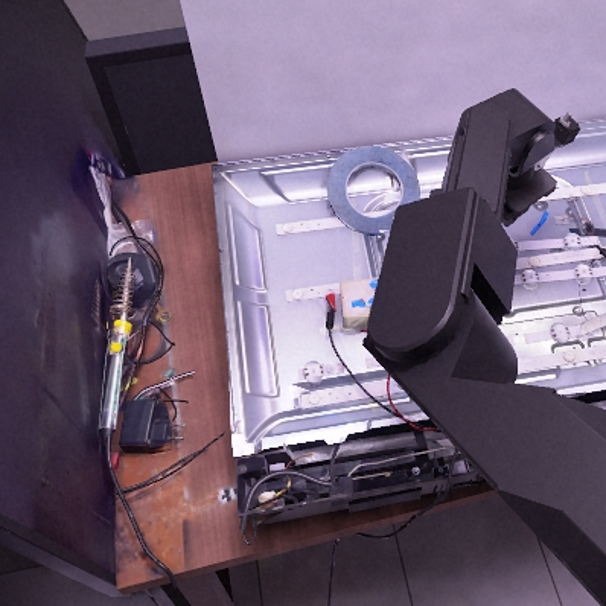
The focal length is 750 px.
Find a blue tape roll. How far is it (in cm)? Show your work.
Location: (335, 184)
Edges: (339, 220), (401, 155)
Apparent size = √((401 - 339)² + (220 - 155)²) = 90 px
True size ≈ 13.3 cm
Distance = focal length · true size / apparent size = 750 · 13.3 / 90 = 110.8 cm
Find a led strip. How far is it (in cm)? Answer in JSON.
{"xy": [577, 241], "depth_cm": 103.0}
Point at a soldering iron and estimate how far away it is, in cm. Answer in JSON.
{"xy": [111, 379], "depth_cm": 92.3}
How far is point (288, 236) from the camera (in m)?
1.02
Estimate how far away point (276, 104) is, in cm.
99.0
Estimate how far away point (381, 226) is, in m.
1.04
